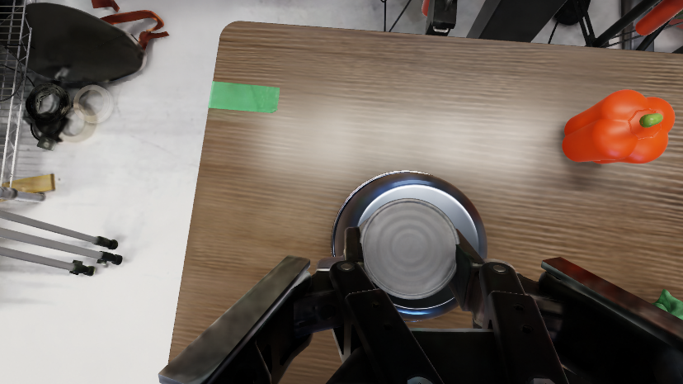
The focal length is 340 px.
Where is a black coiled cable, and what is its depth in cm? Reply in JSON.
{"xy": [52, 121], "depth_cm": 105.1}
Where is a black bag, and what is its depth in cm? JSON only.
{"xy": [94, 48], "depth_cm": 98.4}
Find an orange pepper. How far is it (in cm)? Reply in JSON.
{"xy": [605, 129], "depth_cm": 22.0}
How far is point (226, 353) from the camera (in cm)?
7.9
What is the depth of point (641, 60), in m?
0.275
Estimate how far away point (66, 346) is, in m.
1.006
